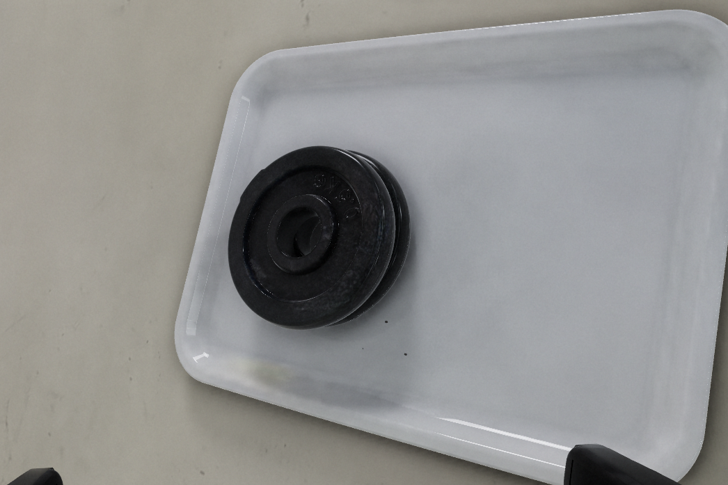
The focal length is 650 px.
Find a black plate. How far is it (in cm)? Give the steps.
Location: (321, 191)
Endpoints: (281, 327), (341, 149)
Size in pixels = √((341 − 281)² + (327 − 149)²) = 188 px
Physical size ≈ 9.2 cm
Distance = focal length × physical size ÷ size in pixels = 650 × 9.2 ÷ 188 = 31.8 cm
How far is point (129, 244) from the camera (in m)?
0.442
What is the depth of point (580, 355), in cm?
26.7
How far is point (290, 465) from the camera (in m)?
0.334
